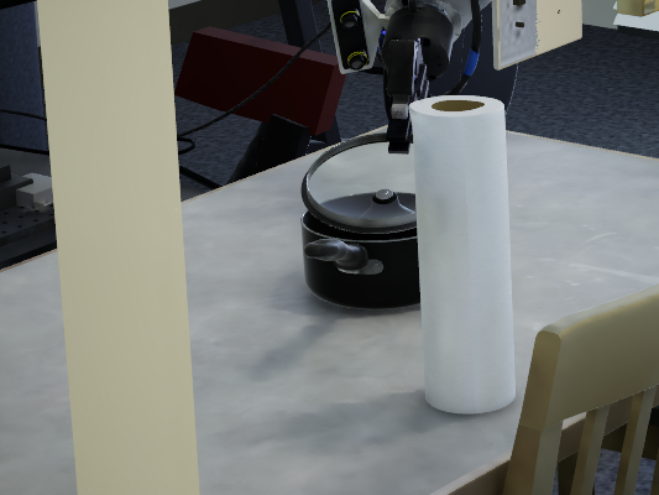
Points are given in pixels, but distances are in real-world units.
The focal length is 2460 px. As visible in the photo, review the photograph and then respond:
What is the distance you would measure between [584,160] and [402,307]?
548 millimetres

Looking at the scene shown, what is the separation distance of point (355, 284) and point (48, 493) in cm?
49.3

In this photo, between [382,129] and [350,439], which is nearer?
[350,439]

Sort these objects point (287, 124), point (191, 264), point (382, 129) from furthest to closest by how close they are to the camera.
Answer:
point (287, 124), point (382, 129), point (191, 264)

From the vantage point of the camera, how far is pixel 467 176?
85.88 inches

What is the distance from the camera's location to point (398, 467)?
214.9 cm

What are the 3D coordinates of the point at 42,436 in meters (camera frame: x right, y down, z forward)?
(-0.262, 0.172, 2.247)

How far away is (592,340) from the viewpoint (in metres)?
2.089

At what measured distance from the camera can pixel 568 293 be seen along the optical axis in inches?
100.13

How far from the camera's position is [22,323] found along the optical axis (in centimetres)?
252.8

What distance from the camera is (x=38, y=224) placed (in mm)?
2831

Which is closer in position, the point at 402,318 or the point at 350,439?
the point at 350,439

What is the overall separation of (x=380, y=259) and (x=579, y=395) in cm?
42.6

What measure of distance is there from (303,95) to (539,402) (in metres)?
2.521

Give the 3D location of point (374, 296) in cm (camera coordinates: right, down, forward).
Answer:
(4.5, 5.0, 250.2)

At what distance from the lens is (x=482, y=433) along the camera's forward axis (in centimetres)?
221.0

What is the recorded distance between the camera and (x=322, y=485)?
6.951 ft
